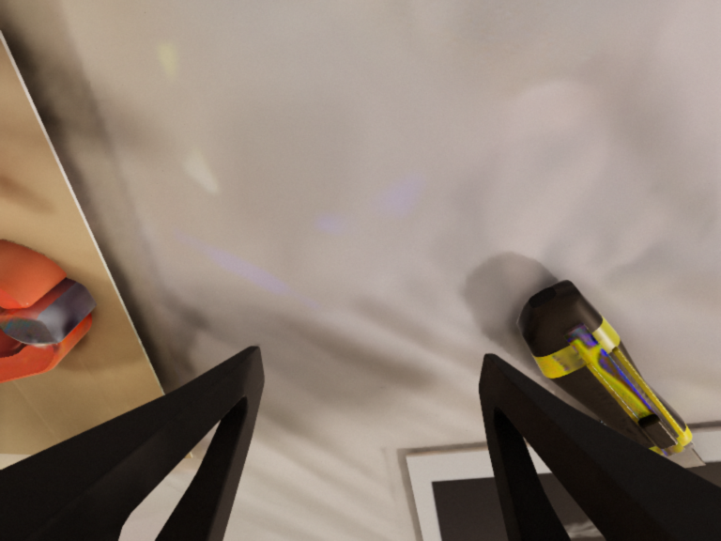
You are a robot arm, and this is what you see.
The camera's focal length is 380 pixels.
### If I drew a straight line from the point at 102,433 to the point at 445,64, how long would it be? (in m)
Approximately 0.137 metres.

### is the point at 45,340 further away than 0.07 metres from cam
Yes or no?
yes

### How far back from the lens is the point at 622,306? (in m)
I'd estimate 0.181 metres.

### Could you tell me how far apart the point at 45,340 and the point at 590,323 really are? (in m)
Roughly 0.227 metres.

